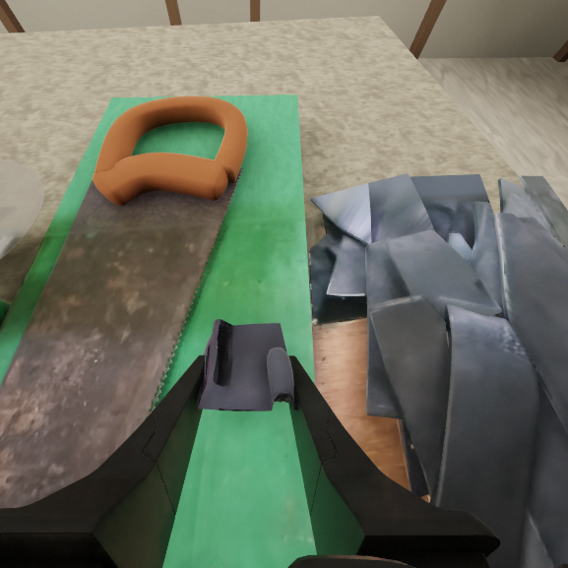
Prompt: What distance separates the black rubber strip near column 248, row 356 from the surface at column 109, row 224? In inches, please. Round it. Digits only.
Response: 7

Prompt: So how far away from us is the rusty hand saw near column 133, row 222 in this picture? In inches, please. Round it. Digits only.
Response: 8

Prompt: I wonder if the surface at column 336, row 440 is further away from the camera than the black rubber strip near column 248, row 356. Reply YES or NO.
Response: NO

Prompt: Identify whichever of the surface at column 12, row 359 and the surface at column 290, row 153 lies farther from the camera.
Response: surface at column 290, row 153

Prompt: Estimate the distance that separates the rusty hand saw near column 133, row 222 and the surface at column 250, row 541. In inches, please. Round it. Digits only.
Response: 9

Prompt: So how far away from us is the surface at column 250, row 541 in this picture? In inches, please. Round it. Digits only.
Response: 6

